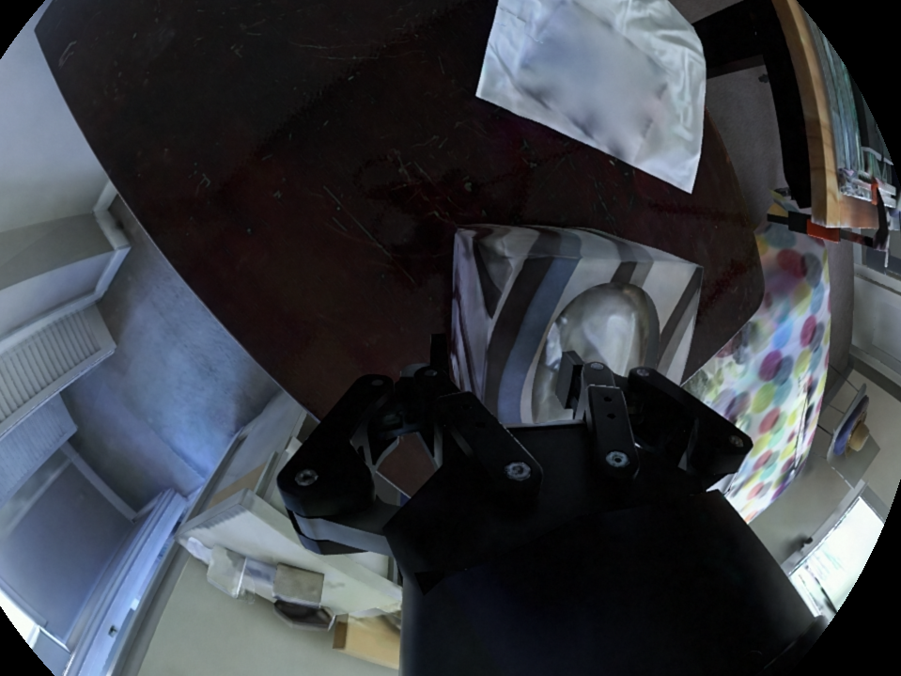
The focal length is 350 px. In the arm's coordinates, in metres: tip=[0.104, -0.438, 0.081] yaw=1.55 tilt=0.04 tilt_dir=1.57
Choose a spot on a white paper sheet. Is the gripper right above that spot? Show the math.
White paper sheet: pixel (561, 74)
Spot straight below the gripper: (466, 293)
Error right in the image ~ 0.078 m
Error up in the image ~ 0.179 m
Image right, in the arm's axes = (cos(yaw), sin(yaw)) = (cos(1.55), sin(1.55)) = (0.021, 1.000)
Image up, in the arm's axes = (-sin(yaw), cos(yaw)) = (-1.000, 0.021)
Move = error right * image right + error up * image up = 0.078 * (0.021, 1.000) + 0.179 * (-1.000, 0.021) = (-0.177, 0.082) m
Target = tip + move = (0.104, -0.438) + (-0.177, 0.082) = (-0.073, -0.356) m
Distance to move = sqrt((-0.177)**2 + 0.082**2) = 0.195 m
Lined up (within 0.02 m)? 0.195 >= 0.02, so no
